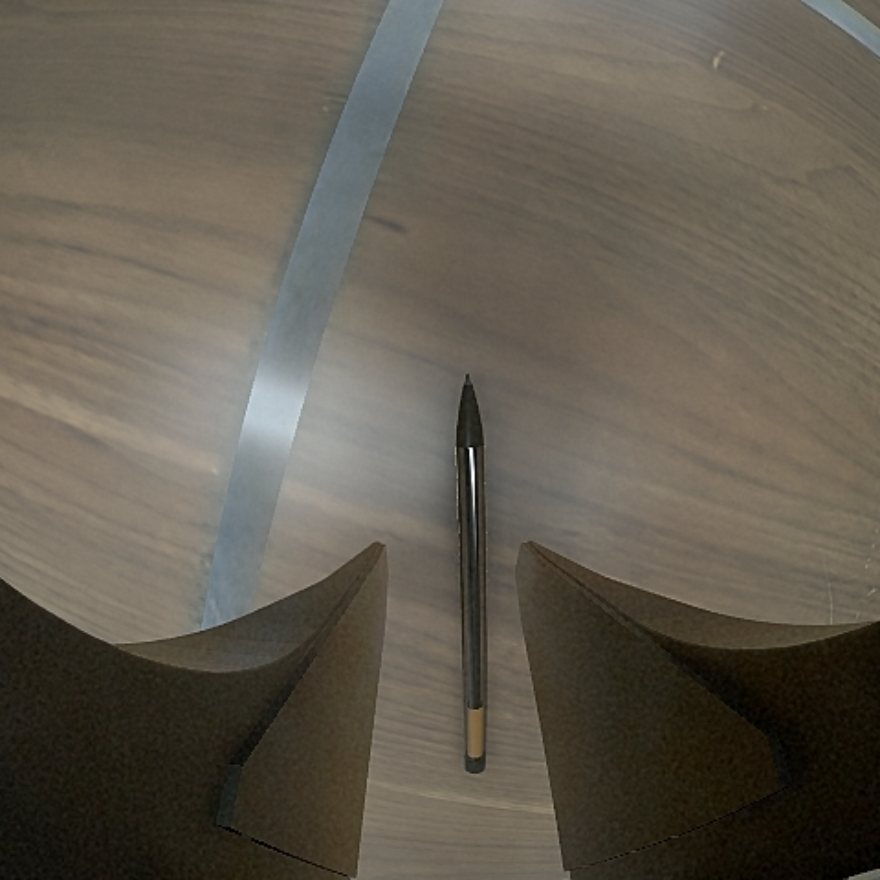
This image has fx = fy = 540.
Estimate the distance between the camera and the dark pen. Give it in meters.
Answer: 0.151 metres
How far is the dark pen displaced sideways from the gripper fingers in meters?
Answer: 0.008 metres to the right
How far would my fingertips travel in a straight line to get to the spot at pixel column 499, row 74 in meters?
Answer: 0.136 metres
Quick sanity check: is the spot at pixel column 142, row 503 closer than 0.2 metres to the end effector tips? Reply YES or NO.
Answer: YES
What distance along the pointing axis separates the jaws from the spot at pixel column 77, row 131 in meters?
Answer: 0.095 metres
